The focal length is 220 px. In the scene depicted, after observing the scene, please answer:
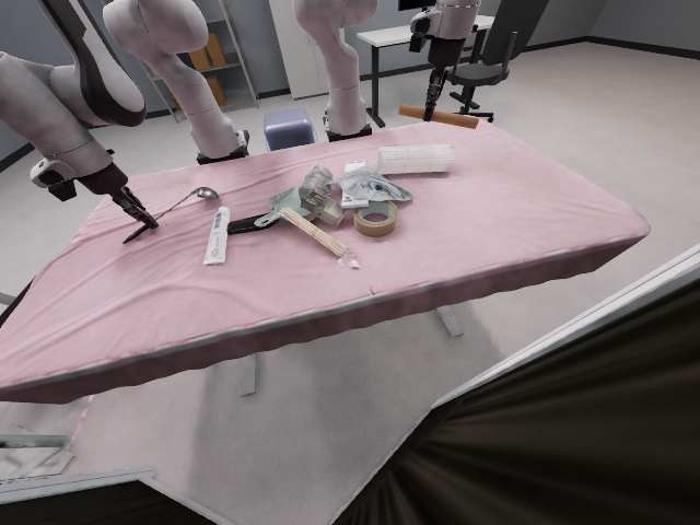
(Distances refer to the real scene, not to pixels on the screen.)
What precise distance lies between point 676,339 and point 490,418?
0.21 meters

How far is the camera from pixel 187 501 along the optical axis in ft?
2.54

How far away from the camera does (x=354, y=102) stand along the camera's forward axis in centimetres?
79.4

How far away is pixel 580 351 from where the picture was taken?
0.22m

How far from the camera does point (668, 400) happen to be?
4.20 inches

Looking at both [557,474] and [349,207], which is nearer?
[557,474]

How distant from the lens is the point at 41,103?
0.38m

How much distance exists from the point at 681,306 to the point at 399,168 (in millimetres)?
608

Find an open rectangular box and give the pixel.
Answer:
(333, 211)

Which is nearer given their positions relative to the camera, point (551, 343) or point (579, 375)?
point (579, 375)

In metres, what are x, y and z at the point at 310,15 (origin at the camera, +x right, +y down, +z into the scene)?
(-0.108, -0.670, 0.606)

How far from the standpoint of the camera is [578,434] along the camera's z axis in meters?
0.14

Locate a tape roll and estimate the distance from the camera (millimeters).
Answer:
[366, 228], 516 millimeters

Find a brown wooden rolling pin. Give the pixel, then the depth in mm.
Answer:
(442, 119), 623 mm

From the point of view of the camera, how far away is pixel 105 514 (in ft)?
1.94

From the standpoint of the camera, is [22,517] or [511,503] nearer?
[511,503]

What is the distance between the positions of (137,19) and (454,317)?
4.896 feet

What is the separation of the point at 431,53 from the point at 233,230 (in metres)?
0.63

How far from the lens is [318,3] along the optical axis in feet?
1.94

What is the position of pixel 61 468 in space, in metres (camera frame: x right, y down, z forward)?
(-1.149, 0.822, 0.890)
